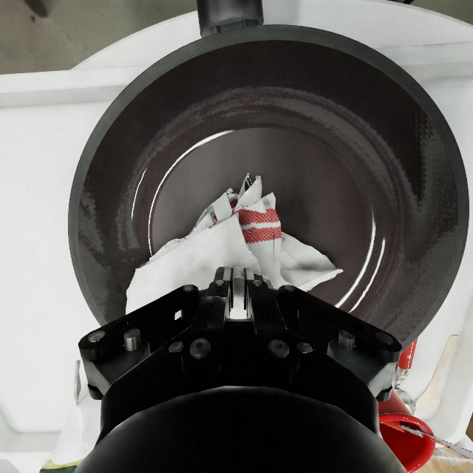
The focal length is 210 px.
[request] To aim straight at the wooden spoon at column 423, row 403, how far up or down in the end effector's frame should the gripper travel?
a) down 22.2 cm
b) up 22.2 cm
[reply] a)
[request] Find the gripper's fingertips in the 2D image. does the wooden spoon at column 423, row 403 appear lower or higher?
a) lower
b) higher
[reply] a)
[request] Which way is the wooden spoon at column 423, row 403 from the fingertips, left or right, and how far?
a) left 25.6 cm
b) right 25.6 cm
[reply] b)
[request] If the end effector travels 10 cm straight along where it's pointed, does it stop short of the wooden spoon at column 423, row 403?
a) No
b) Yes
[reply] a)
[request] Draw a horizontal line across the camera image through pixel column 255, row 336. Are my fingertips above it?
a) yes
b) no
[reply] a)
